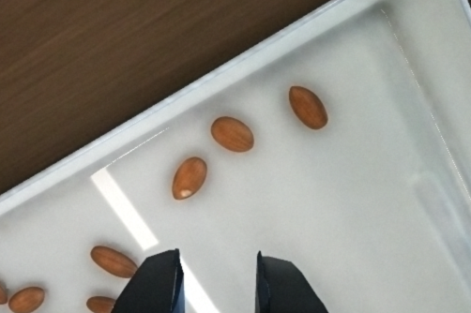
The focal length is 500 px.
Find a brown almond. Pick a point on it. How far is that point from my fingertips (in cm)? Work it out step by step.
Where the fingertips would meet: pixel (218, 283), depth: about 15.9 cm
Brown almond: pixel (115, 266), depth: about 22.1 cm
Forward = object depth - fingertip depth = 22.1 - 15.9 = 6.2 cm
Right of the fingertips: about -4.5 cm
Down from the fingertips: about 1.0 cm
Total distance = sqrt(forward^2 + right^2 + down^2) = sqrt(6.2^2 + (-4.5)^2 + 1.0^2) = 7.7 cm
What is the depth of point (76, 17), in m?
0.191
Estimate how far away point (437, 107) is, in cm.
19.1
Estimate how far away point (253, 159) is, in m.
0.206
